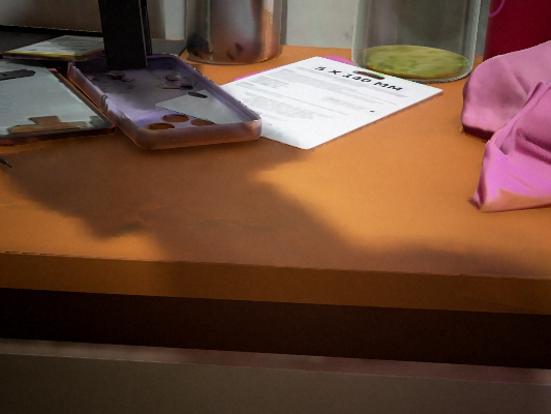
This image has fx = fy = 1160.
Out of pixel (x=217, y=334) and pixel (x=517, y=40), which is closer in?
pixel (x=217, y=334)
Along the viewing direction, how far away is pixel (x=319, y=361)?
615 millimeters
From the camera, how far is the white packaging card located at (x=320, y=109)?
818 millimeters
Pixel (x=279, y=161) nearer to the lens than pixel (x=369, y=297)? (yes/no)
no
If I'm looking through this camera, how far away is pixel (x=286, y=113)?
806 millimeters
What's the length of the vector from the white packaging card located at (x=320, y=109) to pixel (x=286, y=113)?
28 millimeters
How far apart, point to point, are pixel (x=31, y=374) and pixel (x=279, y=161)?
207 millimeters
